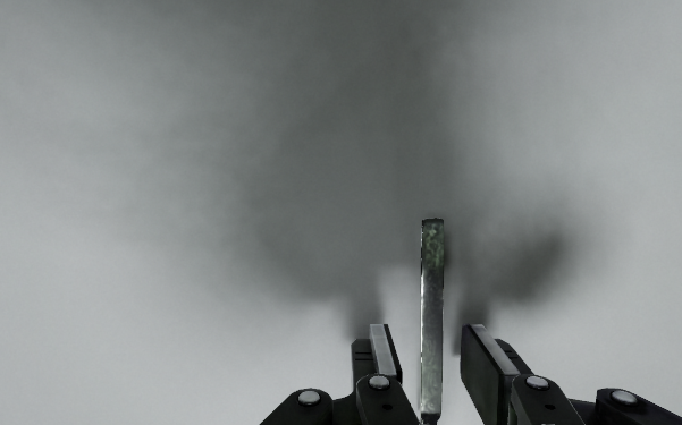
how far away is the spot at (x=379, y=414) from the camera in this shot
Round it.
around 10 cm
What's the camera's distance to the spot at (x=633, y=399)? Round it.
around 11 cm
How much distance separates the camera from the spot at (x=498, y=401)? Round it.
around 12 cm
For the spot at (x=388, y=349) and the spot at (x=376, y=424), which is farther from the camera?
the spot at (x=388, y=349)
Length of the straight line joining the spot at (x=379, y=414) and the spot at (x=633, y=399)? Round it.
around 6 cm
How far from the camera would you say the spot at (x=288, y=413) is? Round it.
around 10 cm
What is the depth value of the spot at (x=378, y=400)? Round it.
around 11 cm
